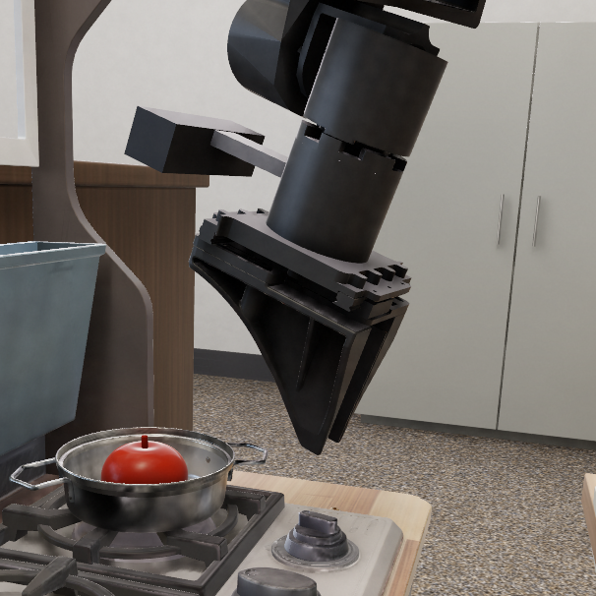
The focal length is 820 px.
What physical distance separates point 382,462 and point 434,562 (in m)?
0.61

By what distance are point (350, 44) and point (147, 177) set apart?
0.66 m

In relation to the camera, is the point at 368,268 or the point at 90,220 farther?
the point at 90,220

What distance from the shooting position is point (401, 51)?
377 millimetres

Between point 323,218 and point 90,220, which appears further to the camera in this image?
point 90,220

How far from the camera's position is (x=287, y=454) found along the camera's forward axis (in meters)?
2.27

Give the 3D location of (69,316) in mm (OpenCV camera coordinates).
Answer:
(-146, 12, 522)

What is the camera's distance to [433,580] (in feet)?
5.09

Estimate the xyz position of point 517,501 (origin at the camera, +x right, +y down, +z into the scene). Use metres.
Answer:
(0.547, 0.504, 1.989)

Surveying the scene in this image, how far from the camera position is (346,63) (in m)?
0.39

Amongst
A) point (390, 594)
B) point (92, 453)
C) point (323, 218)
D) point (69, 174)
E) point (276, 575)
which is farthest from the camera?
point (69, 174)

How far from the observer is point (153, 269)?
1074 mm

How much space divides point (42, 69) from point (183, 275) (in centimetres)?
63.0

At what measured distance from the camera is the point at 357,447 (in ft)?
7.76

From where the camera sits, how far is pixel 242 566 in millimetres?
429

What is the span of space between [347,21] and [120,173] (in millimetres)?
597

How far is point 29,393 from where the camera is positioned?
1.627 feet
